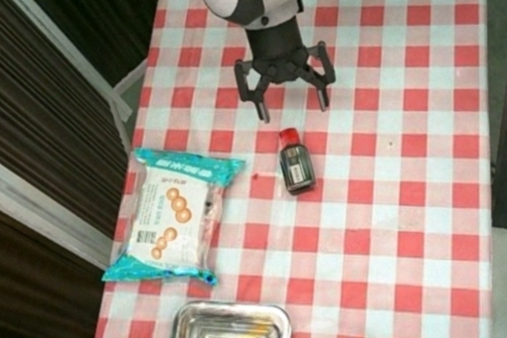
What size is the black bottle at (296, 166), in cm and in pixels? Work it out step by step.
Real span ~ 8.0 cm
Opposite edges: (291, 144), (303, 193)
Span in pixels = sqrt((303 - 291)**2 + (193 - 144)**2) = 50 px
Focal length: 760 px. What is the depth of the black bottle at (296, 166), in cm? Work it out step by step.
Distance = focal length * real span / span in pixels = 760 * 8.0 / 50 = 121.6 cm
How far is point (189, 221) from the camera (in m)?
1.205
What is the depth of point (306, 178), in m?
1.203
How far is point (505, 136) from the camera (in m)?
1.235
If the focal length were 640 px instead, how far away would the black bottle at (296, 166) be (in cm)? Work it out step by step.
Distance = focal length * real span / span in pixels = 640 * 8.0 / 50 = 102.4 cm
